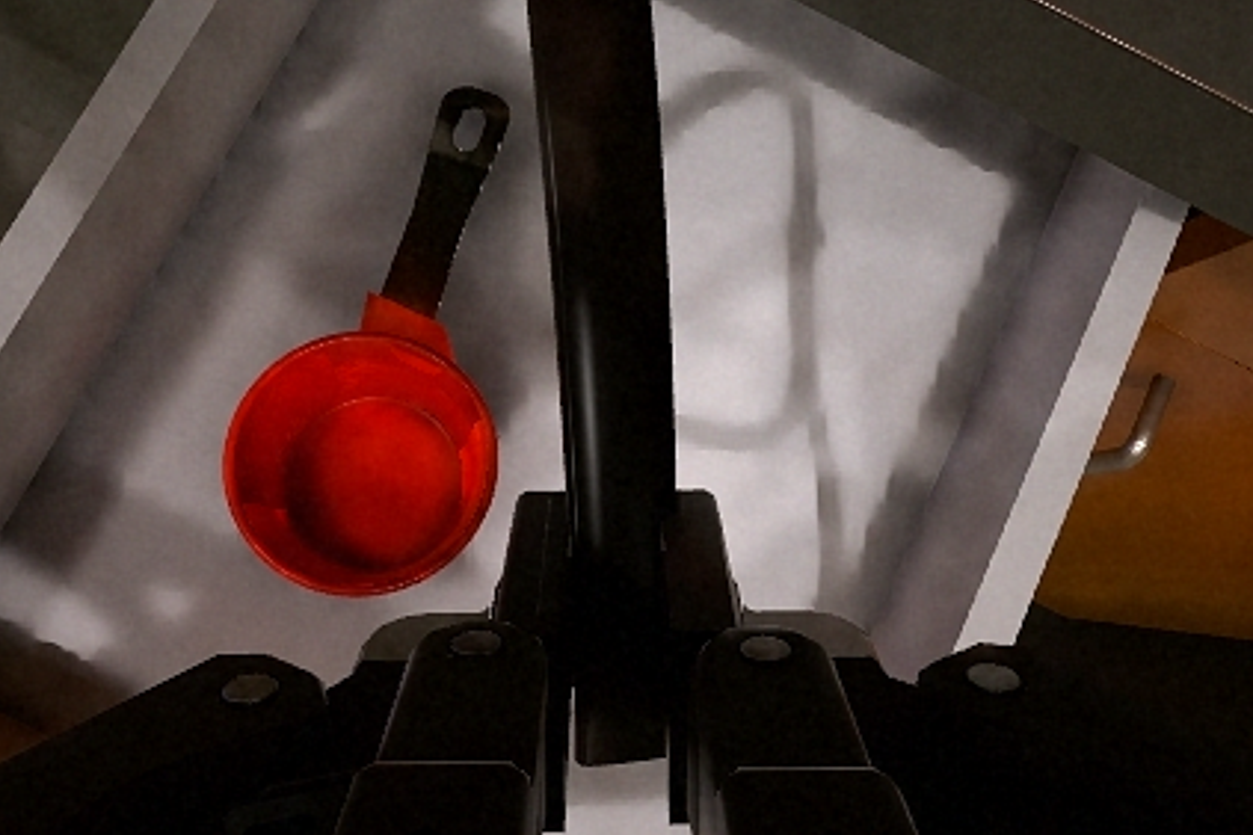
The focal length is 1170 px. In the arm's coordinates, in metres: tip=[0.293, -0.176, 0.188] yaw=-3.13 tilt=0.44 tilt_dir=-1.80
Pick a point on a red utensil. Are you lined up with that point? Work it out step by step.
Red utensil: at (377, 439)
Going straight down, the gripper lands at: (547, 555)
Offset right in the picture ≈ -0.046 m
Offset up in the picture ≈ 0.031 m
Picture right, in the arm's axes = (cos(yaw), sin(yaw)) = (cos(-3.13), sin(-3.13)) = (-1.000, -0.012)
Picture up, in the arm's axes = (-sin(yaw), cos(yaw)) = (0.012, -1.000)
Move = offset right × picture right + offset up × picture up = -0.046 × (-1.000, -0.012) + 0.031 × (0.012, -1.000) = (0.046, -0.030) m
New position = tip + move = (0.293, -0.176) + (0.046, -0.030) = (0.339, -0.206) m
Distance to move = √(0.046² + (-0.030)²) = 0.055 m
Lined up (within 0.02 m)? 0.055 ≥ 0.02, so no
